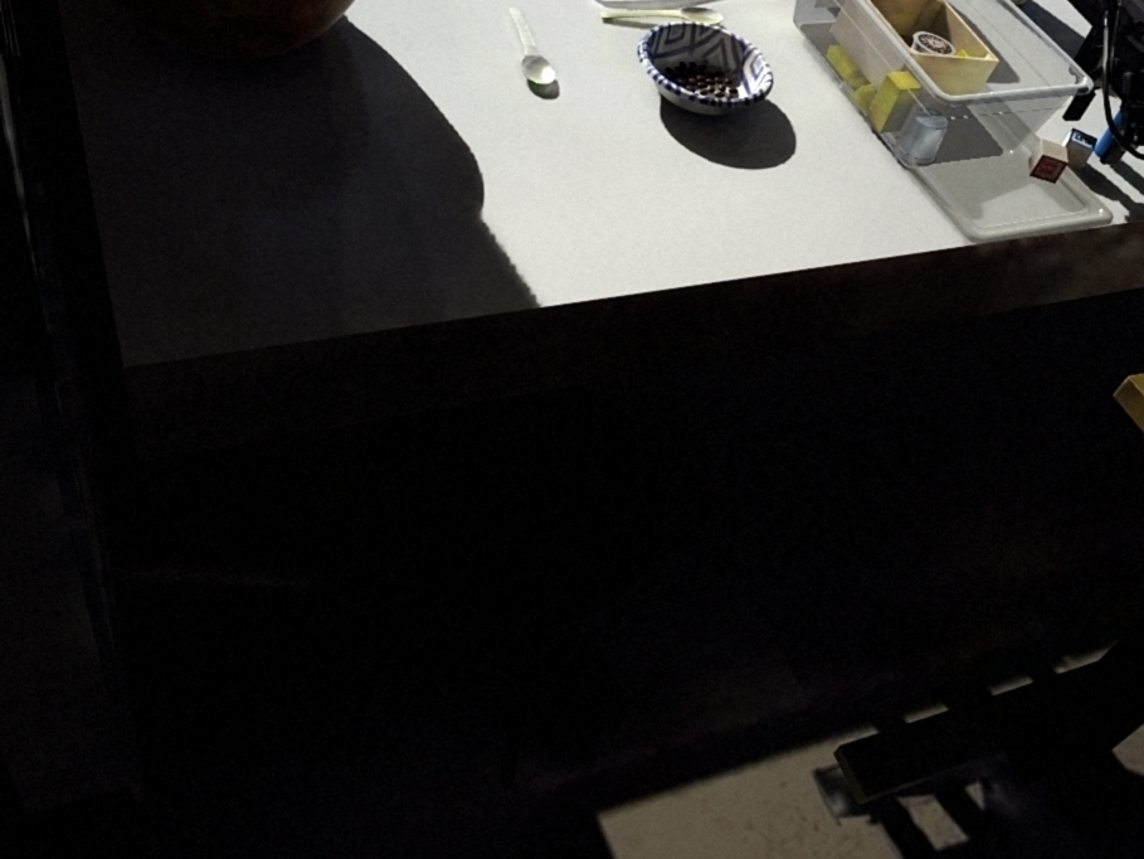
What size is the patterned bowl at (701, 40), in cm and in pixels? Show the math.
Actual span ≈ 14.9 cm
Edge pixels: (639, 40), (766, 96)
Span in the image = √((766 - 639)² + (96 - 40)²) = 139 px
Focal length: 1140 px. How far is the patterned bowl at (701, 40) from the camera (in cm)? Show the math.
Distance = focal length × actual span / span in the image = 1140 × 14.9 / 139 = 122.2 cm
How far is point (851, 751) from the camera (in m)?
1.570
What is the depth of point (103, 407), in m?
1.681
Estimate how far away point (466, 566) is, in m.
1.183
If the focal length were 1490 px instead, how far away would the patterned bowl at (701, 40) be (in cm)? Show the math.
Distance = focal length × actual span / span in the image = 1490 × 14.9 / 139 = 159.7 cm
